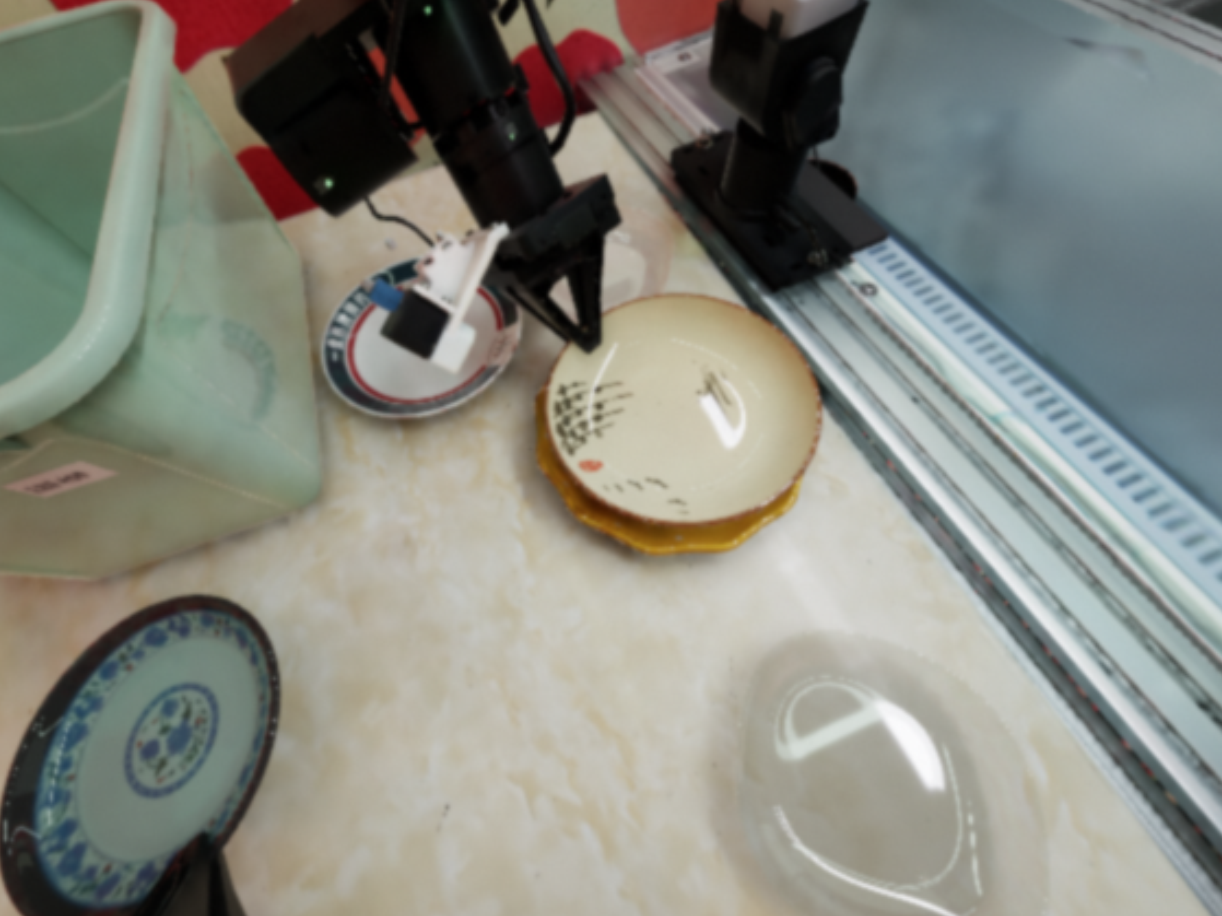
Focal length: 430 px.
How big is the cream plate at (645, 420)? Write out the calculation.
Physical size ~ 17.8 cm
Edges: (544, 409), (821, 409)
Apparent size = 821 - 544 = 277 px
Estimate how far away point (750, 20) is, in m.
0.274
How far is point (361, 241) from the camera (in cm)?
46.2
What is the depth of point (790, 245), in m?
0.374
